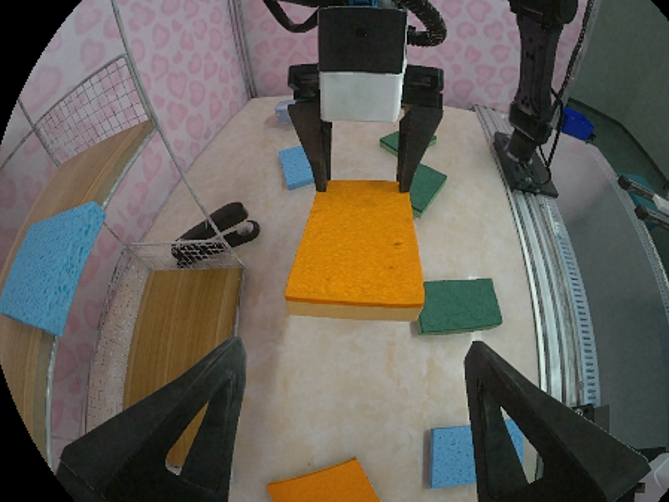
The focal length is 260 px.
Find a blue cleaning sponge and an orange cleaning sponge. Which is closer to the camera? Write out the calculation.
Blue cleaning sponge: pixel (67, 249), depth ≈ 6.9 cm
Orange cleaning sponge: pixel (347, 262), depth ≈ 13.5 cm
Compare the depths: 6.9 < 13.5
Answer: blue cleaning sponge
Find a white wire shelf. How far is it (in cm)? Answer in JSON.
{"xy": [143, 96], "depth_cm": 13.0}
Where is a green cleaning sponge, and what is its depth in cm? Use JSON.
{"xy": [473, 306], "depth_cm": 32.1}
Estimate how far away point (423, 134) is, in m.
0.153
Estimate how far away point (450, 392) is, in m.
0.280
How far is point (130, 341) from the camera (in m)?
0.284
